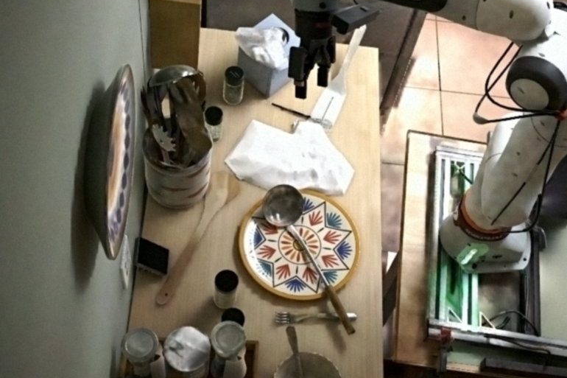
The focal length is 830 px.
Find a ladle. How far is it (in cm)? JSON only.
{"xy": [169, 72], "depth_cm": 158.2}
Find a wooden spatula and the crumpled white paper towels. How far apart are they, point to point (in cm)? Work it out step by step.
Wooden spatula: at (228, 187), depth ≈ 188.2 cm
Crumpled white paper towels: at (268, 156), depth ≈ 191.0 cm
Offset in the image plane ≈ 11.2 cm
Depth offset = 191.0 − 188.2 = 2.8 cm
Distance = √(offset in the image plane² + depth offset²) = √(11.2² + 2.8²) = 11.5 cm
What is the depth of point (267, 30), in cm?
193.4
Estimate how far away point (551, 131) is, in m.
1.48
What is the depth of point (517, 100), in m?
1.39
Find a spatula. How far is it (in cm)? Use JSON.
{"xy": [325, 97], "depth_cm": 205.9}
